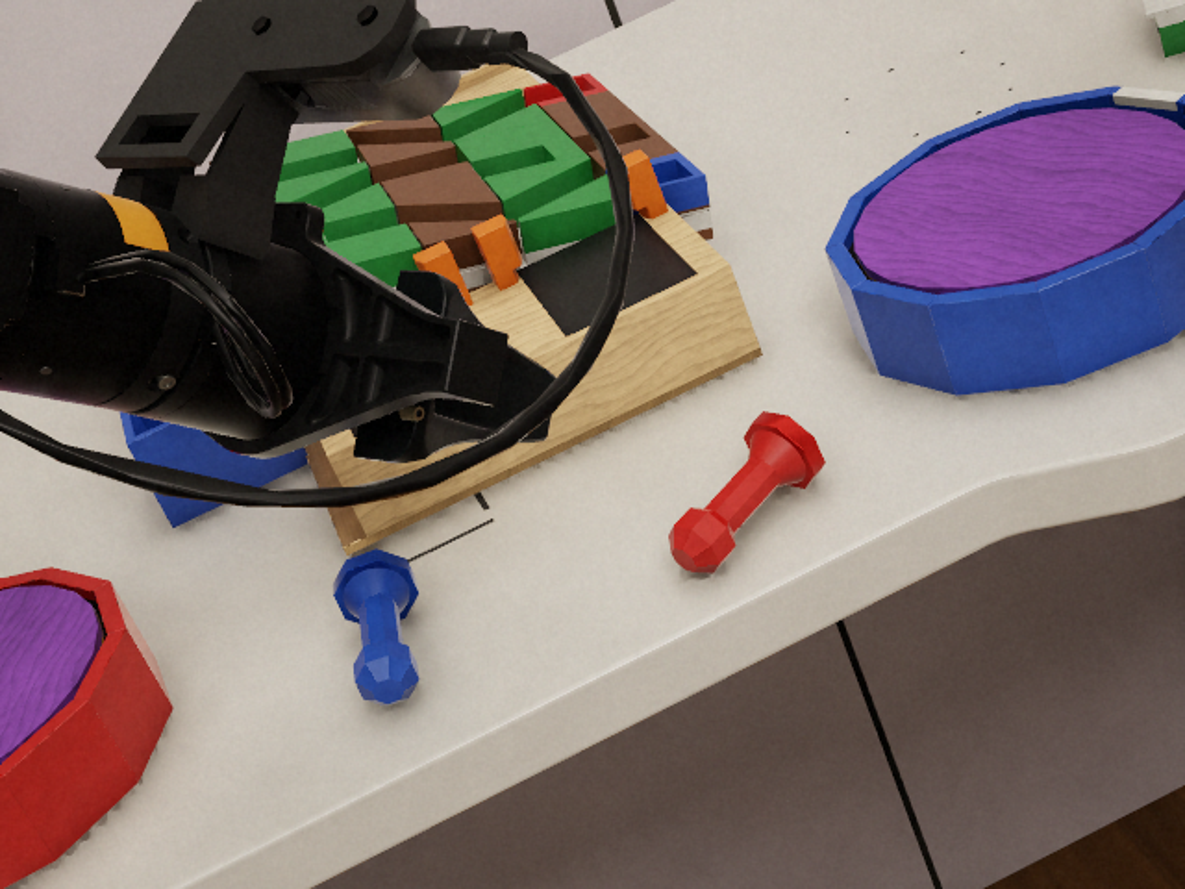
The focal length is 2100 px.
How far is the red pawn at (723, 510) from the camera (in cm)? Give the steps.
True span ≈ 6.4 cm
Opposite edges: (674, 560), (804, 429)
Span in the image = √((804 - 674)² + (560 - 429)²) = 185 px
Distance = focal length × true span / span in the image = 2100 × 6.4 / 185 = 72.6 cm
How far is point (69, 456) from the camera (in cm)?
38.7
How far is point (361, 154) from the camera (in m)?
0.960
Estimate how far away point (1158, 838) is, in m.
1.558
